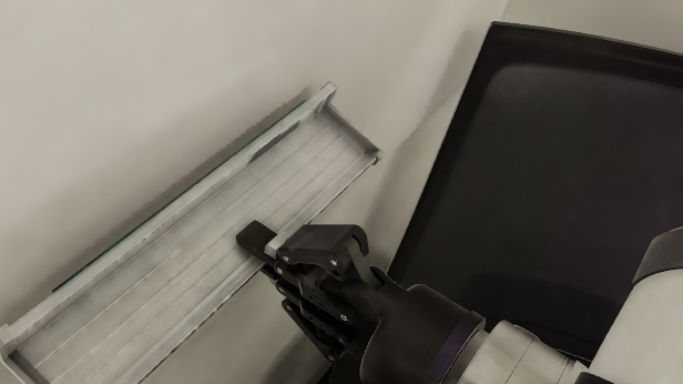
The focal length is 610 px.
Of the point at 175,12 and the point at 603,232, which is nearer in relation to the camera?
the point at 175,12

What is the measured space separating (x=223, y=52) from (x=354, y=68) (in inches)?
8.12

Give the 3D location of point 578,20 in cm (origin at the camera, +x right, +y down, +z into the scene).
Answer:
(37.0, -26.8, 95.3)

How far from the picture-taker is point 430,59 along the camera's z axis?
75.6 cm

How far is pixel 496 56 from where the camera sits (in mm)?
757

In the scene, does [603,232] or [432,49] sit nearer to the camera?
[432,49]

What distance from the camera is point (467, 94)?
77.1 centimetres

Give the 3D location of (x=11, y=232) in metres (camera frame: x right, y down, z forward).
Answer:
(-0.180, 0.022, 0.332)

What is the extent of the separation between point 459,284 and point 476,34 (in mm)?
399

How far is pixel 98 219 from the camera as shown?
1.272 ft

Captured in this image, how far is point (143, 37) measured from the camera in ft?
1.088

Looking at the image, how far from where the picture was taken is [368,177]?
89.7cm

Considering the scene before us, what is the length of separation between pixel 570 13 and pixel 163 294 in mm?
810

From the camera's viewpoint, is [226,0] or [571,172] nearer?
[226,0]

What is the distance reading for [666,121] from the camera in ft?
2.723

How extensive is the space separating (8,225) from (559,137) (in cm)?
72.0

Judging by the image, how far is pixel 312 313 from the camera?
1.333 ft
